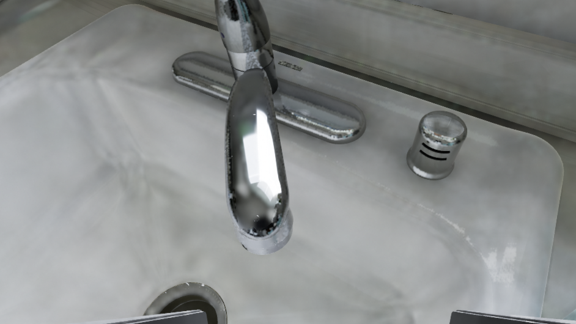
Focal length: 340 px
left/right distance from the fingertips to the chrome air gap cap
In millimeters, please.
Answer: right: 94
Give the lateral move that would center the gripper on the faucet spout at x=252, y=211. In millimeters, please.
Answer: left: 29
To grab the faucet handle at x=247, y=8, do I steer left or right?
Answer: left
